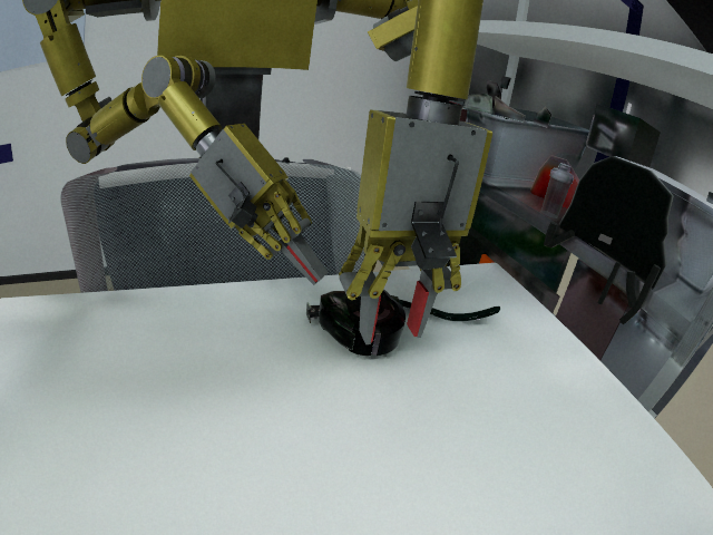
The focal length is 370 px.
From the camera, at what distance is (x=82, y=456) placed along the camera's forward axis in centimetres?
23.5

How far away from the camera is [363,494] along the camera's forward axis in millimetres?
267

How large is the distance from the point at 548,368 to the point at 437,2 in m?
0.431

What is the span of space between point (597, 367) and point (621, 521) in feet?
0.789

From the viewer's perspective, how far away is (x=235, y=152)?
402 millimetres

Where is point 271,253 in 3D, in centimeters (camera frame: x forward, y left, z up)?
(44.8, 10.5, 1.7)

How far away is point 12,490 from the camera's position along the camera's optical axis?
0.177m

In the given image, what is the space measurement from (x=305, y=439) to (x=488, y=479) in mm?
173

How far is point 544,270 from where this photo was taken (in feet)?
4.915

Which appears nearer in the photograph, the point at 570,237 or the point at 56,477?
the point at 56,477

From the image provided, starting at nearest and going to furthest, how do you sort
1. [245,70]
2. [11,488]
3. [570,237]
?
[11,488], [245,70], [570,237]

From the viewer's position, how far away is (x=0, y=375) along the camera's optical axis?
0.268 m

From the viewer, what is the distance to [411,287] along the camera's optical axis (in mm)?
551

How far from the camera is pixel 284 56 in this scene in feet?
2.034

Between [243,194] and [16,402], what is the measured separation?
35.7 centimetres

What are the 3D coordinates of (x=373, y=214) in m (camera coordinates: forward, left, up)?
(0.274, -0.013, 0.040)

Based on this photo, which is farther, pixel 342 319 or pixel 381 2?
pixel 381 2
